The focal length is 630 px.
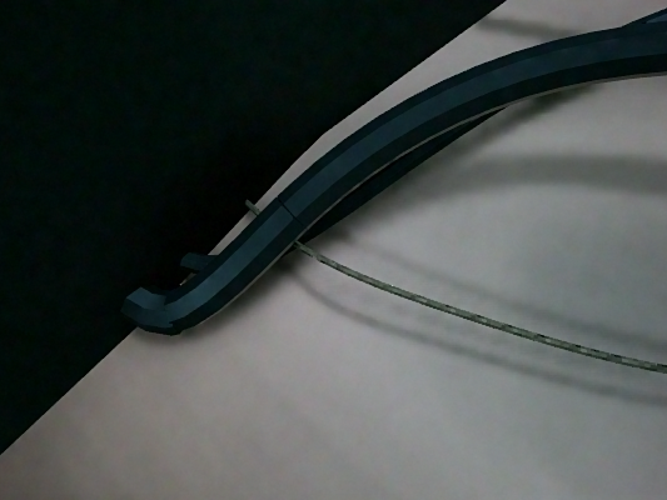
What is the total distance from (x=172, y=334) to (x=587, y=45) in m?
0.11

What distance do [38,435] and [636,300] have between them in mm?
133

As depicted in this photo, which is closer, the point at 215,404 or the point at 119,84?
the point at 119,84

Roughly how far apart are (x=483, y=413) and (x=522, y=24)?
0.364 ft

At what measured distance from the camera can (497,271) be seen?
140 mm

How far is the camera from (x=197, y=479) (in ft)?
0.42

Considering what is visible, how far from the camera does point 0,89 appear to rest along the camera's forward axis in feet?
0.32

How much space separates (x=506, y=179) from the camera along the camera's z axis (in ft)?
0.50

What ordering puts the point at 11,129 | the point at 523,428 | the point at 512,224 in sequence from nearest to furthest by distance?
the point at 11,129, the point at 523,428, the point at 512,224

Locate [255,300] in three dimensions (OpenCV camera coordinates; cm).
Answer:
(-1.8, 1.2, 14.8)

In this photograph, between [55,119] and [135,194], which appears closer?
[55,119]

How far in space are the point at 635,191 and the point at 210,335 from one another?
0.10 metres

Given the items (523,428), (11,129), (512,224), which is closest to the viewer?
(11,129)

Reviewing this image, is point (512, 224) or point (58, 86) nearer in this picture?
point (58, 86)

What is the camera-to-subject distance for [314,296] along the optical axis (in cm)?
14.5

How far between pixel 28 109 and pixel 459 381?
0.311 ft

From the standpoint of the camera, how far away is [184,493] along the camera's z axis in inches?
5.02

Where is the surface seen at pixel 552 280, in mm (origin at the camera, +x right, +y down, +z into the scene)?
(47, 7, 136)

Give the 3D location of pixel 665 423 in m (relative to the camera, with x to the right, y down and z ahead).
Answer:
(0.061, 0.032, 0.117)

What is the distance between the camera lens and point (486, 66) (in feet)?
0.43

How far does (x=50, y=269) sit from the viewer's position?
4.81 inches

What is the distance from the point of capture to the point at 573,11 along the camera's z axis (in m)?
0.17

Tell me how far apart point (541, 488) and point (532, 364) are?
24mm
